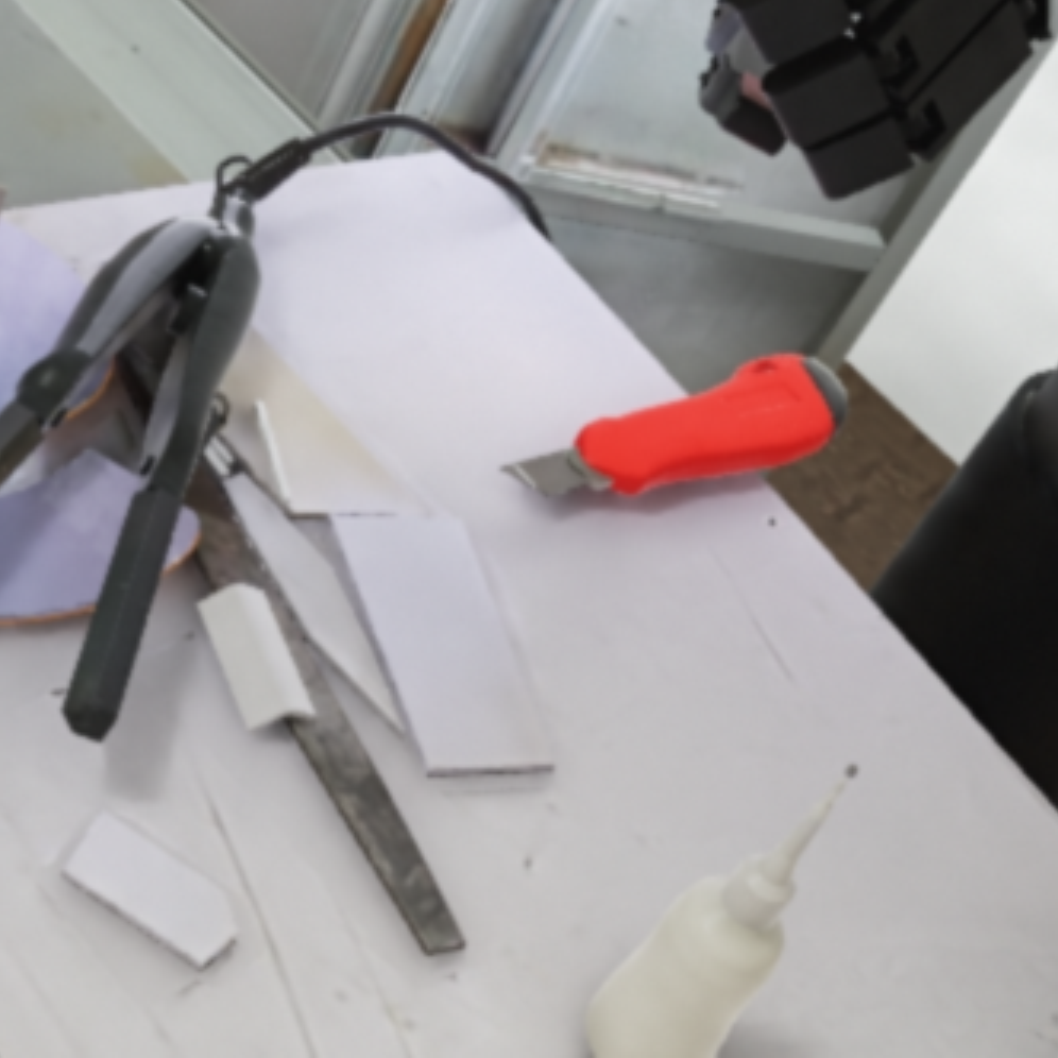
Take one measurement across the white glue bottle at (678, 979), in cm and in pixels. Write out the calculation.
True size ~ 3.5 cm
Edge pixels: (637, 946), (732, 1023)
Apparent size = sqrt((732 - 637)**2 + (1023 - 946)**2) = 122 px
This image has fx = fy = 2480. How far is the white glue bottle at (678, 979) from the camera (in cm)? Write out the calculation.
Distance = focal length * true size / apparent size = 2480 * 3.5 / 122 = 71.1 cm
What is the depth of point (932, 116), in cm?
85.6
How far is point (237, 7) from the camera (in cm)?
204.6
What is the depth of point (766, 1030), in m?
0.774
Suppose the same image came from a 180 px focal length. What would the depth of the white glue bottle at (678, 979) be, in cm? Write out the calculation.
Distance = focal length * true size / apparent size = 180 * 3.5 / 122 = 5.2 cm
